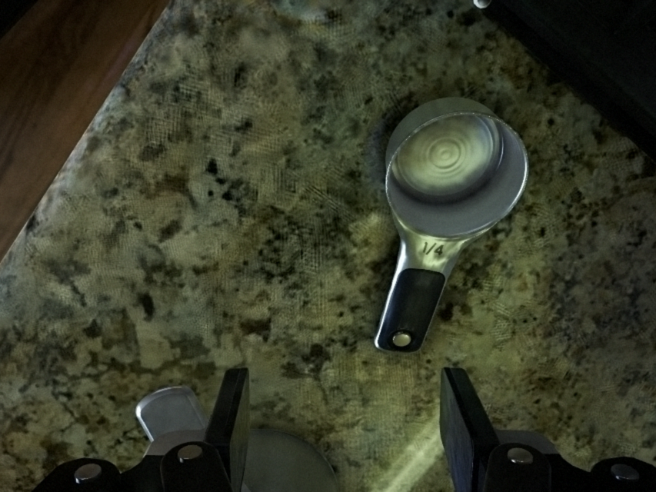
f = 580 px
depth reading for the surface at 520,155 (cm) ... 24
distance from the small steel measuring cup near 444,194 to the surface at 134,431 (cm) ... 20
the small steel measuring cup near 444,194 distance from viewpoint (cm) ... 27
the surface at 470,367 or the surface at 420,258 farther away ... surface at 470,367
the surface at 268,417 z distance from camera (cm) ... 30
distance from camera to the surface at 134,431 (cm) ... 30
